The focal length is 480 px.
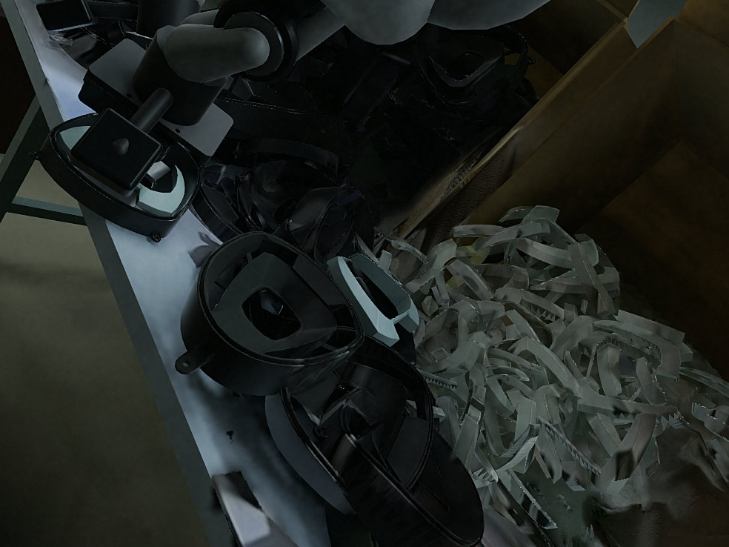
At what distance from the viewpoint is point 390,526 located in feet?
1.086

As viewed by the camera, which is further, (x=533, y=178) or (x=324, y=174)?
(x=533, y=178)

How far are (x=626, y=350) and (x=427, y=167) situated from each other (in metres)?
0.330

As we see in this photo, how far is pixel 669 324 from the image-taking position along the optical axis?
0.772m

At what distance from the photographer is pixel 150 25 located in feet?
1.550

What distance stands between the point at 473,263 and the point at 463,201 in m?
0.126

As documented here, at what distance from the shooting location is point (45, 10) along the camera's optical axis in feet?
1.468

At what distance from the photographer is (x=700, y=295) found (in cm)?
86.6

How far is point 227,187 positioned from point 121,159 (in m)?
0.285

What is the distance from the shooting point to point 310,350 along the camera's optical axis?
384 millimetres

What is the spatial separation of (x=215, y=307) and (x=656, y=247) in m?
0.871

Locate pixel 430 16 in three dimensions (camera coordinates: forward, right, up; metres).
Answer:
(0.136, 0.019, 0.072)

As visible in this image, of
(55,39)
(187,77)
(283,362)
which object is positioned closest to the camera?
(283,362)

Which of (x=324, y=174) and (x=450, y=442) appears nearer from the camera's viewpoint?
(x=450, y=442)

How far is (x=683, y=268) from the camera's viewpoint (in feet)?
2.900

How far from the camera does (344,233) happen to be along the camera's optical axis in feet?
1.950

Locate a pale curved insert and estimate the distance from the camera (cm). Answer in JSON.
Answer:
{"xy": [161, 204], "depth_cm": 46.1}

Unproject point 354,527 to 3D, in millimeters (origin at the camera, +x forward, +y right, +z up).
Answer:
(348, -7, -182)
